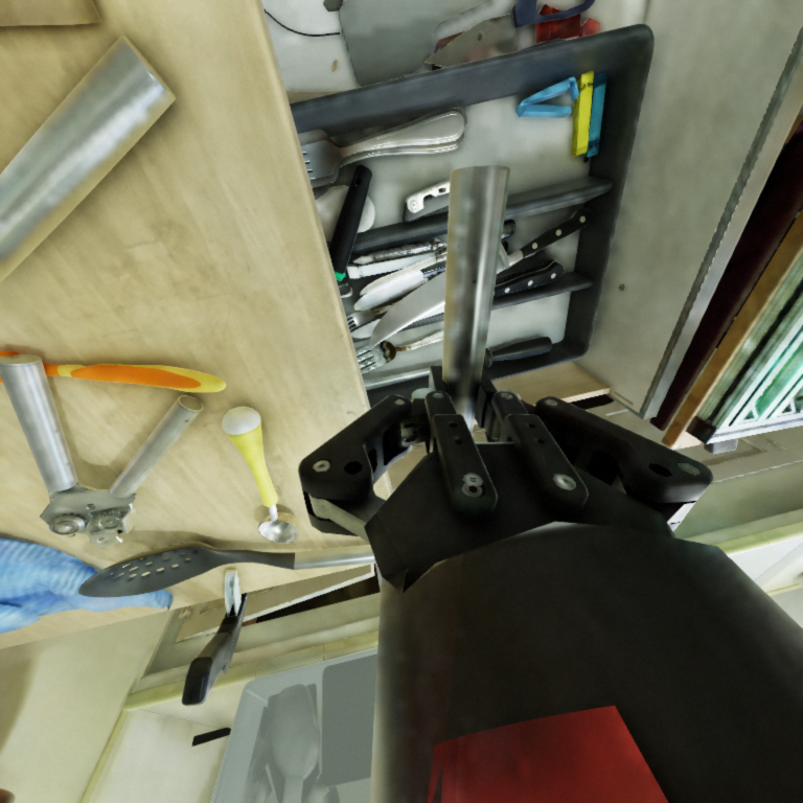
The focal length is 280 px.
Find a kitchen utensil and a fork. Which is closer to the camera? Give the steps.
Kitchen utensil: pixel (462, 347), depth ≈ 12.9 cm
Fork: pixel (421, 135), depth ≈ 28.2 cm
Compare the depths: 12.9 < 28.2
Answer: kitchen utensil
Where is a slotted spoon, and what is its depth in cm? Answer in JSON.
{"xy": [116, 589], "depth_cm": 29.2}
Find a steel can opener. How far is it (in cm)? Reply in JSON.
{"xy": [42, 427], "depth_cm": 18.9}
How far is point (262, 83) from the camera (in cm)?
13.7
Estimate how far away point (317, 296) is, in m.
0.20
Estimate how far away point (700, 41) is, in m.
0.24
